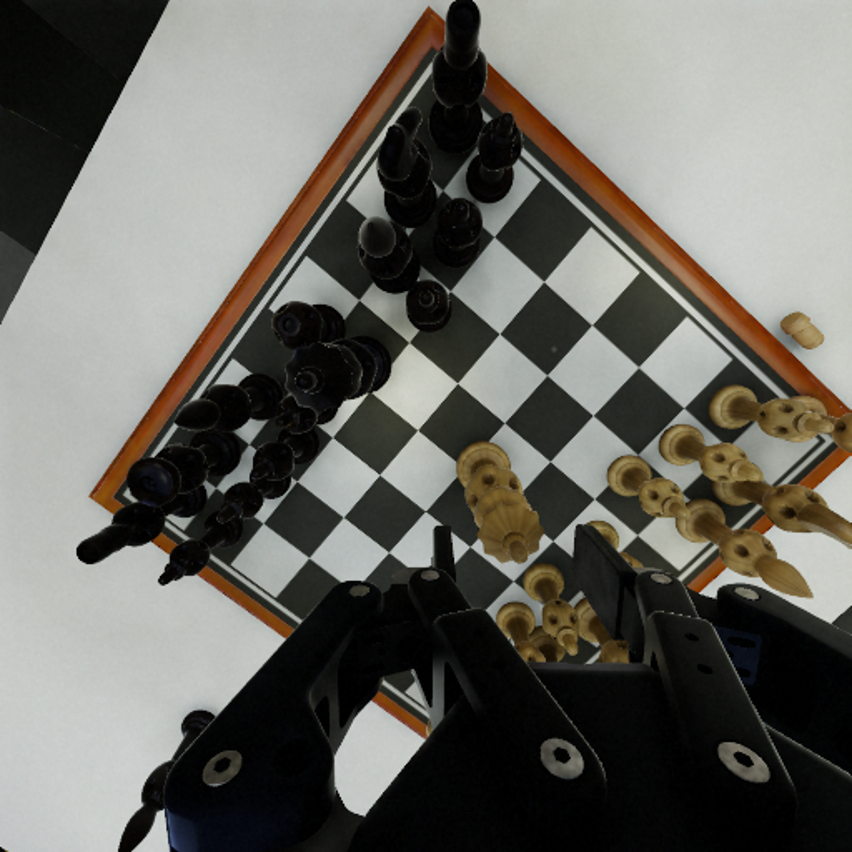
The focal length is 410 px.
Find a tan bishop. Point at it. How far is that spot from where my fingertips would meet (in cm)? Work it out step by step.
Where the fingertips would meet: pixel (510, 545), depth ≈ 16.0 cm
Tan bishop: pixel (744, 556), depth ≈ 22.1 cm
Ahead = object depth - fingertip depth = 22.1 - 16.0 = 6.1 cm
Right of the fingertips ≈ 13.8 cm
Down from the fingertips ≈ 2.4 cm
Distance = √(ahead² + right² + down²) = √(6.1² + 13.8² + 2.4²) = 15.3 cm
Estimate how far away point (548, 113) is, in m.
0.241
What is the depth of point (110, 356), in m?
0.278
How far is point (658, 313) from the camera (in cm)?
24.9
